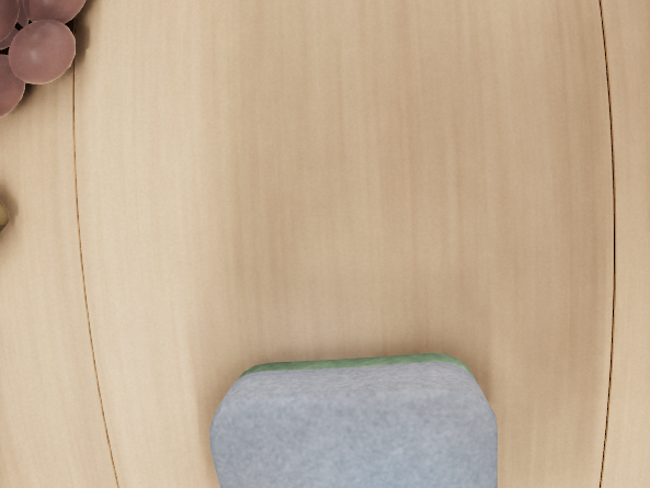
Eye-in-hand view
The depth of point (609, 453) is 0.141 m.
The depth of point (81, 115) is 0.146 m.
The depth of point (166, 326) is 0.148 m.
The depth of point (206, 445) is 0.150 m.
The depth of point (561, 327) is 0.140 m.
The depth of point (534, 70) is 0.136 m.
In the real scene, point (81, 115) and point (534, 70) are separated by 0.123 m, point to point.
